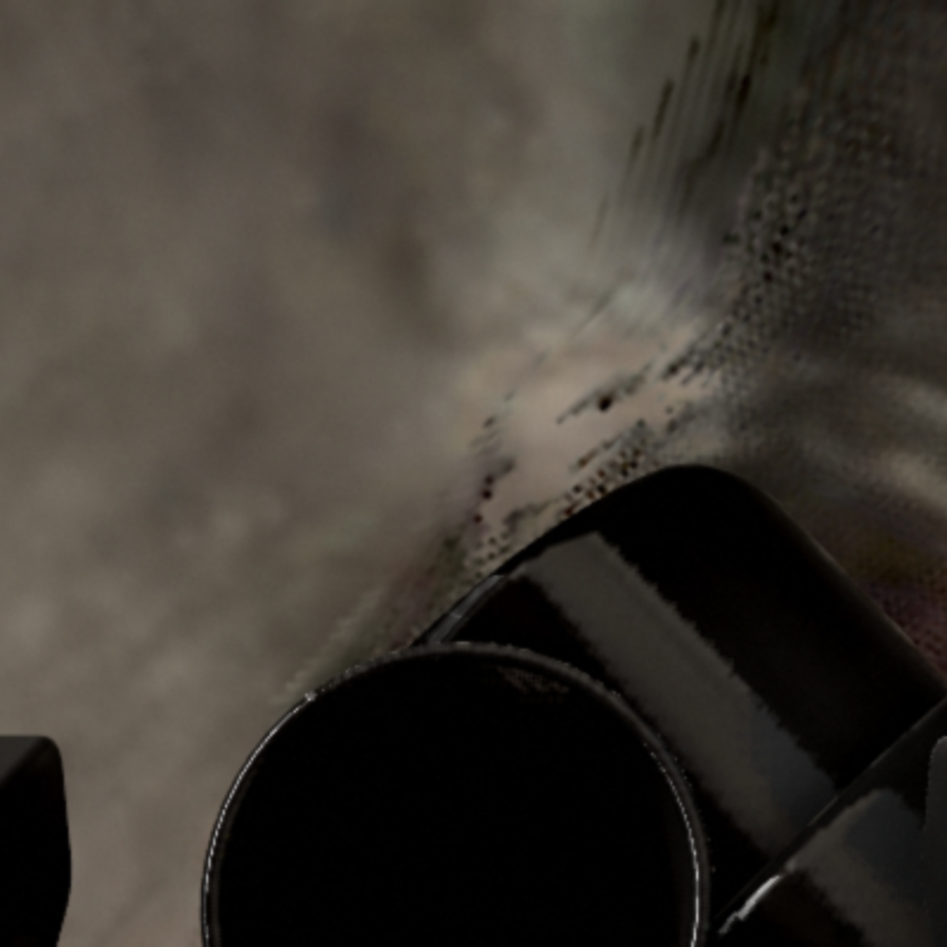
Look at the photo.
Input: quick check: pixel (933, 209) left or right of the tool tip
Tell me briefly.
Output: Should be right.
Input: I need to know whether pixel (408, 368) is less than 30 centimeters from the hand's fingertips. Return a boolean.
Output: True
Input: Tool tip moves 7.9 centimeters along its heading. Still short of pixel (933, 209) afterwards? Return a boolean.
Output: True
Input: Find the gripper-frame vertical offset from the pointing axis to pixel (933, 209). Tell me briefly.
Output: Target offset 2 centimeters up.
